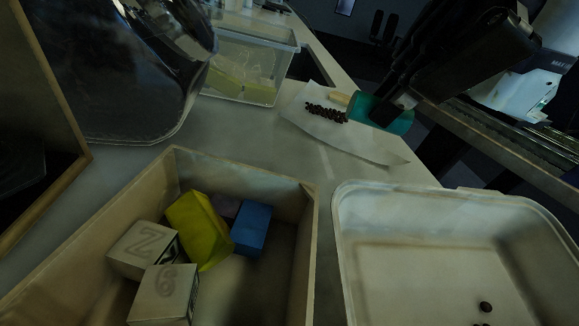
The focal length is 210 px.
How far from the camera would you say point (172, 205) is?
0.17 meters

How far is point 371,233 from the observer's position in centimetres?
20.0

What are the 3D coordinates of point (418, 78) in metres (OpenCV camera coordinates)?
(0.091, -0.060, 0.148)

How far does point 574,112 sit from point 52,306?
3.364 ft

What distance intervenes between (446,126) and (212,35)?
0.64m

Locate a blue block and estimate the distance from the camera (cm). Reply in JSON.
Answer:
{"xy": [250, 246], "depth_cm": 16.6}

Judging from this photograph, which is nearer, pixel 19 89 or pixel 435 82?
pixel 435 82

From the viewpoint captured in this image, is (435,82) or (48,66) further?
(48,66)

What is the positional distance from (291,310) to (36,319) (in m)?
0.13

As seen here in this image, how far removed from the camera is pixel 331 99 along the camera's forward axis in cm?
49.5

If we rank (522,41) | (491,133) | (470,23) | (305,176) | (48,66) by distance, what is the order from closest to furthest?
1. (522,41)
2. (470,23)
3. (48,66)
4. (305,176)
5. (491,133)

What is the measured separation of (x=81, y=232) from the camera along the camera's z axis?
111 millimetres

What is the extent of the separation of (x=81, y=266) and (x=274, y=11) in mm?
2034

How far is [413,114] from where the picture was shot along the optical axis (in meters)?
0.20

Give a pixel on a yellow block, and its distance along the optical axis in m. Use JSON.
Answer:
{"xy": [209, 246], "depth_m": 0.156}

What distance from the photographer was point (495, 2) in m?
0.12

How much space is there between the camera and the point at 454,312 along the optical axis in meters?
0.17

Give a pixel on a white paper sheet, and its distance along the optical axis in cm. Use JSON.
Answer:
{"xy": [296, 112], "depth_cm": 41.1}

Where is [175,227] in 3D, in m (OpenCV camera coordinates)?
(-0.091, 0.051, 0.167)

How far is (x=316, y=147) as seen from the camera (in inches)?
13.32
